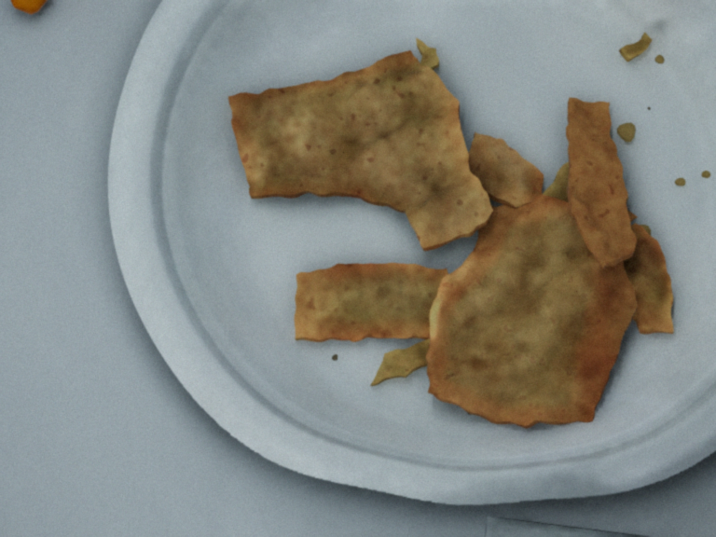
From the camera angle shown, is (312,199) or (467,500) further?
(312,199)

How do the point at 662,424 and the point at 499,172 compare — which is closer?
the point at 662,424

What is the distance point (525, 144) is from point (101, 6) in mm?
100

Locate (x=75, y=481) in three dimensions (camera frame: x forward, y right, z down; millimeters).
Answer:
(358, -57, 43)

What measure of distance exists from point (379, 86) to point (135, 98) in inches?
2.04

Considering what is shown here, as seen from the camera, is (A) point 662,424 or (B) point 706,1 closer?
(A) point 662,424

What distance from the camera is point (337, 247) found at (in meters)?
0.370

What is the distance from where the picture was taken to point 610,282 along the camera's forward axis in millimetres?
359

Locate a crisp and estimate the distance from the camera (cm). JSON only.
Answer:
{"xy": [602, 210], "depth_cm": 36.0}

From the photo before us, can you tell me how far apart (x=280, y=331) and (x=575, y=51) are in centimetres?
8.9

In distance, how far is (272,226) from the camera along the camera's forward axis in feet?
1.221

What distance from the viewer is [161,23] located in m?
0.373

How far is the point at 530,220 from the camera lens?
14.33 inches

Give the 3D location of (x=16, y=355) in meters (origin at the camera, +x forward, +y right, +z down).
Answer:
(0.367, -0.071, 0.018)

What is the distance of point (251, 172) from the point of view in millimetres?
373

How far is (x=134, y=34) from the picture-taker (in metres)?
0.391

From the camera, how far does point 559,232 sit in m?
0.363

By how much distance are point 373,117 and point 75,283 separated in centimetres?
7.2
